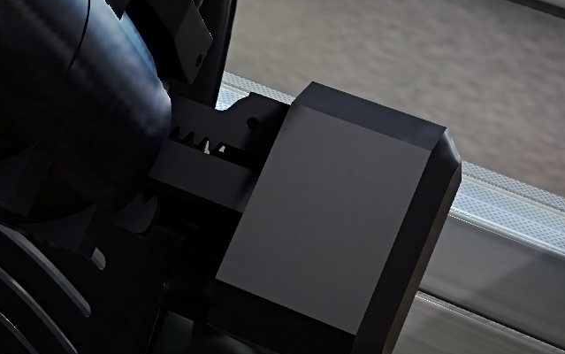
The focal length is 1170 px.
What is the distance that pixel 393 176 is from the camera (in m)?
0.26

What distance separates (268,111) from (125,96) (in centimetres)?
4.7

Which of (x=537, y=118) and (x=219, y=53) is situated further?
(x=537, y=118)

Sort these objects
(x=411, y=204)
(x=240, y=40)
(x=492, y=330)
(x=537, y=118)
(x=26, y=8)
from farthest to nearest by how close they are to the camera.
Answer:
(x=240, y=40), (x=537, y=118), (x=492, y=330), (x=411, y=204), (x=26, y=8)

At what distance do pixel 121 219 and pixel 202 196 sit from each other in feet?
0.07

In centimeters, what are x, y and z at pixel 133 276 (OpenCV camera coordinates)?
(-6.8, 4.5, 52.4)

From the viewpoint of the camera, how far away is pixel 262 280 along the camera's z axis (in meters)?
0.25

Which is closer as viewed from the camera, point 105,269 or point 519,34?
point 105,269

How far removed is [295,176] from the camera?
0.848ft

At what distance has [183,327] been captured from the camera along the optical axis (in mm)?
526

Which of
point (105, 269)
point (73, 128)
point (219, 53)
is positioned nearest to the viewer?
point (73, 128)

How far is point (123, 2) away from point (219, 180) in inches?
2.03

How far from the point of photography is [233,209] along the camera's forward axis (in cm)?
26.5

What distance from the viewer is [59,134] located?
0.22 metres

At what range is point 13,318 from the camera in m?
0.61

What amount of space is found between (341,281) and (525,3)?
0.74m

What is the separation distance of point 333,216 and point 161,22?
0.06 m

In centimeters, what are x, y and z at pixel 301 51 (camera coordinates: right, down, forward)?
(1.6, -11.0, 103.2)

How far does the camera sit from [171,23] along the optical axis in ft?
0.83

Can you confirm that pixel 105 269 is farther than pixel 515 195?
No

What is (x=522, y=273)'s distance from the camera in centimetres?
88.1

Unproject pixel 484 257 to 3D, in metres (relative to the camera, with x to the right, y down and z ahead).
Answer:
(0.152, 0.060, 0.887)

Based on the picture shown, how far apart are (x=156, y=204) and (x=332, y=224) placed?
4.6cm
